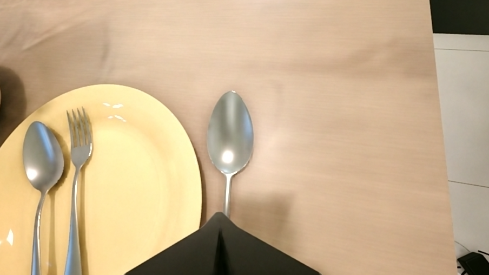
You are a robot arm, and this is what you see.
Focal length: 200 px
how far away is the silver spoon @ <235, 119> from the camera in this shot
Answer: approximately 17.8 cm
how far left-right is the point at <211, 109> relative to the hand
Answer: left by 0.6 cm
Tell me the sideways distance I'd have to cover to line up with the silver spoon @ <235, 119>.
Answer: right by 1.5 cm
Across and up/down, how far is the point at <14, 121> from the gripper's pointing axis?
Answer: left by 24.6 cm, then up by 4.4 cm
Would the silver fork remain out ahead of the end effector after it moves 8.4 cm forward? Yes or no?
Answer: no
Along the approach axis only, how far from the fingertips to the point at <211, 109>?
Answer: approximately 9.6 cm
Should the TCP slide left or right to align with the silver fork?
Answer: left
